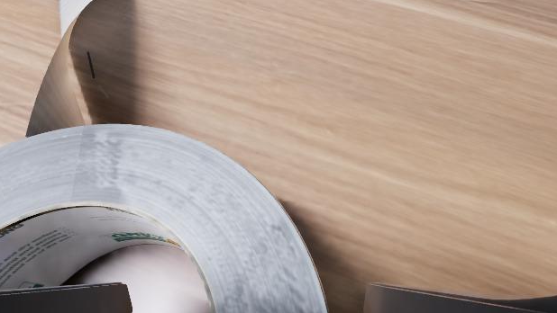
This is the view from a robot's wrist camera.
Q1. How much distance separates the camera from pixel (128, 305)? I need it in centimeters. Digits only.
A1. 10.4

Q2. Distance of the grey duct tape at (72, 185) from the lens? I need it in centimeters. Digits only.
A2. 9.7

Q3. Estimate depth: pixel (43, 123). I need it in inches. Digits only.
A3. 4.5

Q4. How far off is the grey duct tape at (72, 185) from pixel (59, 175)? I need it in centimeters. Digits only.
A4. 0.6

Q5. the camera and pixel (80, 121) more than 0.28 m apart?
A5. No.

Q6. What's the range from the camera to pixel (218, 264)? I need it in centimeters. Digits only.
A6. 8.6

